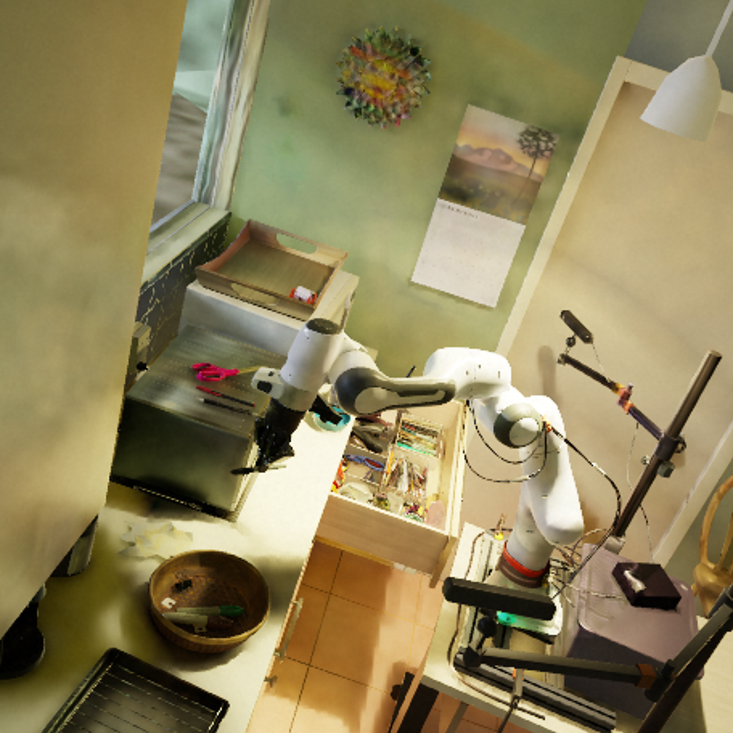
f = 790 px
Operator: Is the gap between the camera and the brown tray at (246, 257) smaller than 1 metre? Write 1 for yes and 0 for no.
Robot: 0
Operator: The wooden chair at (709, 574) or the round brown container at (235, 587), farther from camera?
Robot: the wooden chair
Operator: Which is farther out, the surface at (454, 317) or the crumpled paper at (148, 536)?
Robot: the surface at (454, 317)
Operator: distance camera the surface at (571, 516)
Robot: around 1.83 metres
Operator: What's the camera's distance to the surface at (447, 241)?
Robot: around 2.65 metres
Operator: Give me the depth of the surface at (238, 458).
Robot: around 1.81 metres
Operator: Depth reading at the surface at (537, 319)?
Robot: around 2.75 metres
